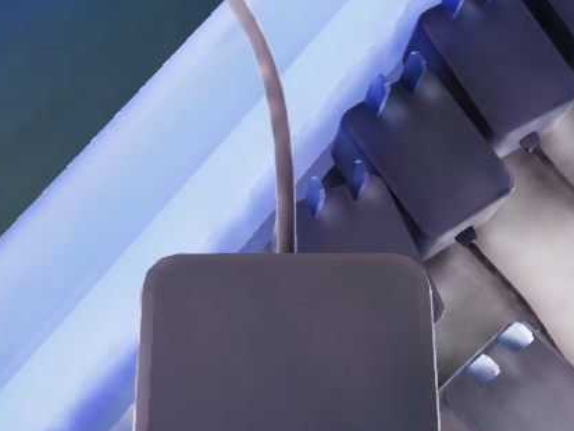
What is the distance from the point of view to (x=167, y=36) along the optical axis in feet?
1.023

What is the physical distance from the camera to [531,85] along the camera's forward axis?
0.918 ft

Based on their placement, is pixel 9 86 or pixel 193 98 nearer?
pixel 193 98

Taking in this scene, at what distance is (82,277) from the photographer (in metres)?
0.190

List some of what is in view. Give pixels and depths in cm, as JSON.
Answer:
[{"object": "adapter", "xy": [284, 377], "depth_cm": 10.1}]

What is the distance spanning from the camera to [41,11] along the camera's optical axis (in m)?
0.311

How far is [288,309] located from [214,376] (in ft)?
0.036

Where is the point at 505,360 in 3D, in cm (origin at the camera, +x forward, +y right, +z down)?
(25.0, 5.9, 3.9)

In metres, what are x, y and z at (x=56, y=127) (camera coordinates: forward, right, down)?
(0.297, -0.073, -0.028)

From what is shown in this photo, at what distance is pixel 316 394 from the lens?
100 mm

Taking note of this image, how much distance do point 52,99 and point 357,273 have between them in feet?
0.710

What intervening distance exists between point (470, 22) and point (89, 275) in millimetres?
152

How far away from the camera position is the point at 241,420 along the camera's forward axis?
9.9 cm

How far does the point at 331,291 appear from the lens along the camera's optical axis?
105 mm

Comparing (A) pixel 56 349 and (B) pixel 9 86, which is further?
(B) pixel 9 86

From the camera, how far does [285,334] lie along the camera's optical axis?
4.04 inches

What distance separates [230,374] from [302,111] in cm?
16.7

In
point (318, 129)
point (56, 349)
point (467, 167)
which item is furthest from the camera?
point (318, 129)
